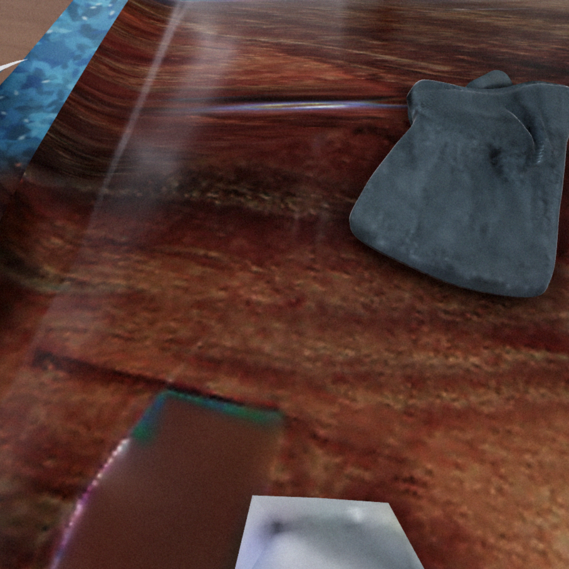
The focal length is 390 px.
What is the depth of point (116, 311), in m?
0.241
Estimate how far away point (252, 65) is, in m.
0.329
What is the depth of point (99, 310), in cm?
24.1
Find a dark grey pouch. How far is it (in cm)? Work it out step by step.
Position in the image: (479, 192)
Endpoints: (385, 157), (561, 197)
Span in pixels = √((561 - 385)² + (197 - 157)²) = 180 px
True span ≈ 11.3 cm
Distance = focal length × true span / span in pixels = 390 × 11.3 / 180 = 24.5 cm
